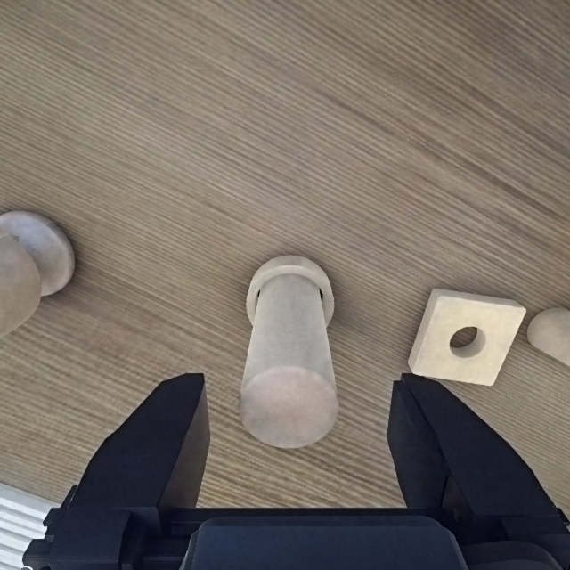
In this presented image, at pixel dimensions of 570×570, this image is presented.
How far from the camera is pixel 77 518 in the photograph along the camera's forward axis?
6.7 centimetres

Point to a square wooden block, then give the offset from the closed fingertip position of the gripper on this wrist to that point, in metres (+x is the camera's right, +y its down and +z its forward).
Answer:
[496,331], offset (0.099, -0.012, 0.076)

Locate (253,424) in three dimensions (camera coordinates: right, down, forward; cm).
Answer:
(-0.9, 4.1, 11.5)

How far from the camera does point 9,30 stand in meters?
0.158

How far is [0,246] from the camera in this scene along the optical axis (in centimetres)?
14.7

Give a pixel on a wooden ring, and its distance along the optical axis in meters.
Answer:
(288, 264), 0.177 meters

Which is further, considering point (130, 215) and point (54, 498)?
point (54, 498)

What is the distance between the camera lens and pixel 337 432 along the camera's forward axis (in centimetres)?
23.0

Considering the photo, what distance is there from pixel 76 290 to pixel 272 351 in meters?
0.133

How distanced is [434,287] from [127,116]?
0.532 ft

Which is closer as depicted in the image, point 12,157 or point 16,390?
point 12,157

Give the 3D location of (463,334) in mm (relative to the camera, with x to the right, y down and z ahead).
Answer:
(93, 26, 205)

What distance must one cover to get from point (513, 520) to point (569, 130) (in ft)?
0.555

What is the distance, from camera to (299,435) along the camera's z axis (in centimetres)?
11.6

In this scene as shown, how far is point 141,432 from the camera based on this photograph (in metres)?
0.086

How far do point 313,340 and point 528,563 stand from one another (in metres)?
0.078

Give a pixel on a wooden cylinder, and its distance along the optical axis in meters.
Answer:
(307, 394), 0.111 meters

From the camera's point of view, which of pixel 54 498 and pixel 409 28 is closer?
pixel 409 28

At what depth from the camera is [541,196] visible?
178 millimetres

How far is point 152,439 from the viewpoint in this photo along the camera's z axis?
0.083m
